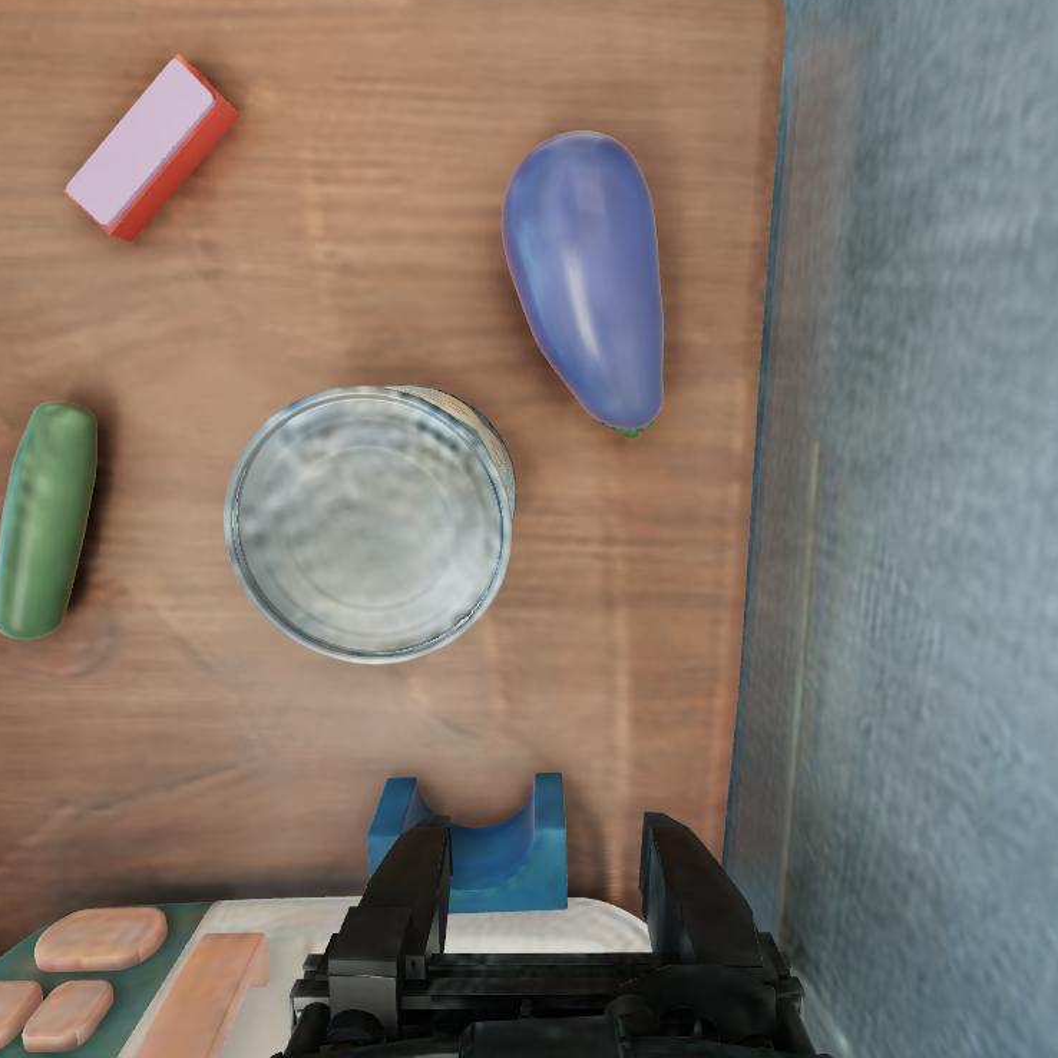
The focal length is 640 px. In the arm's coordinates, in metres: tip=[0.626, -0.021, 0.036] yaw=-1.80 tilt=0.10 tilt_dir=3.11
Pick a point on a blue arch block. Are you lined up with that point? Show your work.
Blue arch block: pixel (493, 866)
Where the gripper would land: (543, 749)
Offset right in the picture ≈ -0.016 m
Offset up in the picture ≈ -0.027 m
Picture right, in the arm's axes = (cos(yaw), sin(yaw)) = (cos(-1.80), sin(-1.80)) = (-0.227, -0.974)
Picture up, in the arm's axes = (-sin(yaw), cos(yaw)) = (0.974, -0.227)
Move = offset right × picture right + offset up × picture up = -0.016 × (-0.227, -0.974) + (-0.027) × (0.974, -0.227) = (-0.023, 0.022) m
Target = tip + move = (0.626, -0.021) + (-0.023, 0.022) = (0.603, 0.001) m
Distance to move = √((-0.023)² + 0.022²) = 0.032 m
Lined up (within 0.02 m)? 0.032 ≥ 0.02, so no
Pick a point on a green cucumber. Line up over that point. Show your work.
Green cucumber: pixel (19, 584)
Where the gripper would land: (543, 749)
Offset right in the picture ≈ -0.150 m
Offset up in the picture ≈ 0.067 m
Picture right, in the arm's axes = (cos(yaw), sin(yaw)) = (cos(-1.80), sin(-1.80)) = (-0.227, -0.974)
Picture up, in the arm's axes = (-sin(yaw), cos(yaw)) = (0.974, -0.227)
Move = offset right × picture right + offset up × picture up = -0.150 × (-0.227, -0.974) + 0.067 × (0.974, -0.227) = (0.099, 0.131) m
Target = tip + move = (0.626, -0.021) + (0.099, 0.131) = (0.725, 0.110) m
Distance to move = √(0.099² + 0.131²) = 0.164 m
Already lined up (within 0.02 m)? 0.164 ≥ 0.02, so no
